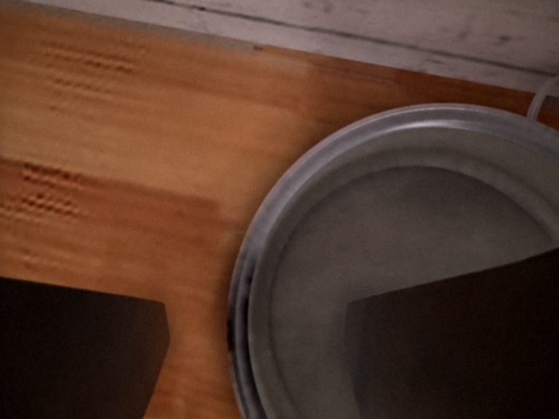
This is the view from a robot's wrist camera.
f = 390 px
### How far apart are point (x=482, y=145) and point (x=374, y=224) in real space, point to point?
They're about 3.5 centimetres apart.

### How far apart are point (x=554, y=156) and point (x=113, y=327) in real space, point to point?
They're about 10.4 centimetres apart.

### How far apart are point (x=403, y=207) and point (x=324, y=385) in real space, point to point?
They're about 5.4 centimetres apart.

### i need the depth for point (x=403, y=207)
Maybe 11.4 centimetres.

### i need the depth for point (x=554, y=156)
Depth: 9.6 centimetres.

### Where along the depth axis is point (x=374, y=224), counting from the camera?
It's 11.3 centimetres away.

